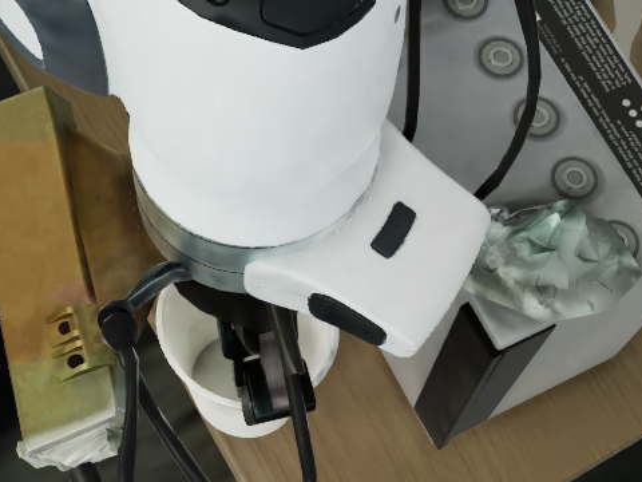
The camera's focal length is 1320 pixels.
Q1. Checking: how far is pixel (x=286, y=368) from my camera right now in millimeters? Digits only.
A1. 493

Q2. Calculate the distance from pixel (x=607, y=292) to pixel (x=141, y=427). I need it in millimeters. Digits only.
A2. 866

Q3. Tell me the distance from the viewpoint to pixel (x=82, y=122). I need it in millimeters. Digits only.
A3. 852

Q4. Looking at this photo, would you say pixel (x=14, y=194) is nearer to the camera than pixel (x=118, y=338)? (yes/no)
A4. no

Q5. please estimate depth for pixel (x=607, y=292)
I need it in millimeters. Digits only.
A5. 602

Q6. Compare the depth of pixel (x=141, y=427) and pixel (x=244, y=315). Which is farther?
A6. pixel (x=141, y=427)

